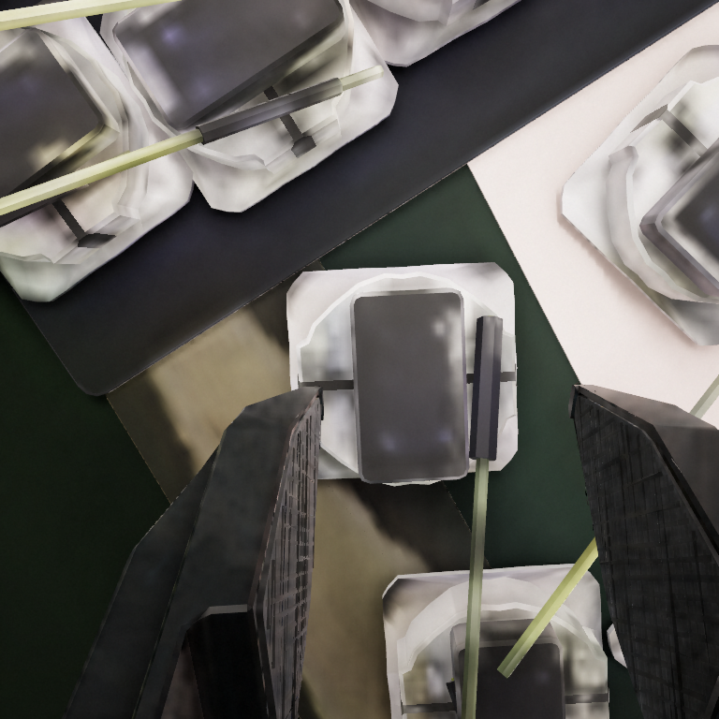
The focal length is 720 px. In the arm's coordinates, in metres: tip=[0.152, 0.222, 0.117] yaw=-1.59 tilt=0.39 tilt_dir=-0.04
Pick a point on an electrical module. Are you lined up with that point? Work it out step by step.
Electrical module: pixel (453, 344)
Going straight down, the gripper lands at: (438, 349)
Gap right in the picture ≈ 0.003 m
Gap up in the picture ≈ 0.001 m
Picture right, in the arm's axes = (cos(yaw), sin(yaw)) = (cos(-1.59), sin(-1.59)) = (-0.019, -1.000)
Picture up, in the arm's axes = (-sin(yaw), cos(yaw)) = (1.000, -0.019)
Move = gap right × picture right + gap up × picture up = 0.003 × (-0.019, -1.000) + 0.001 × (1.000, -0.019) = (0.001, -0.003) m
Goal = tip + move = (0.152, 0.222) + (0.001, -0.003) = (0.153, 0.219) m
Distance to move = √(0.001² + (-0.003)²) = 0.003 m
Lined up (within 0.02 m)? 0.003 < 0.02, so yes
